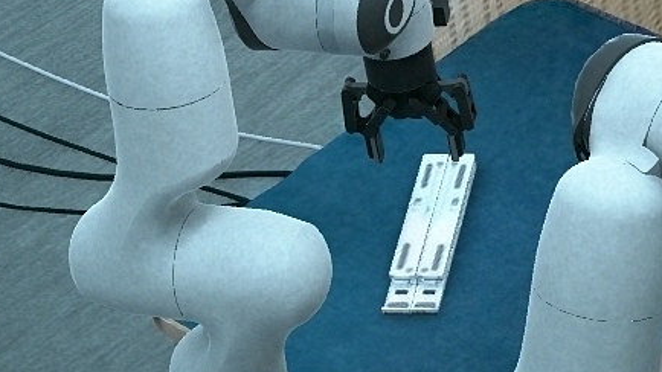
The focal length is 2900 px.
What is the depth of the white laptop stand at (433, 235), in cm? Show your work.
Physical size ≈ 6.6 cm
Edges: (402, 227), (457, 242)
Apparent size = √((457 - 402)² + (242 - 227)²) = 57 px
Depth = focal length × physical size / apparent size = 2900 × 6.6 / 57 = 335.8 cm
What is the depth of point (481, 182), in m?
3.307
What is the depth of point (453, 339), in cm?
309.3
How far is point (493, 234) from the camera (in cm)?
322.7
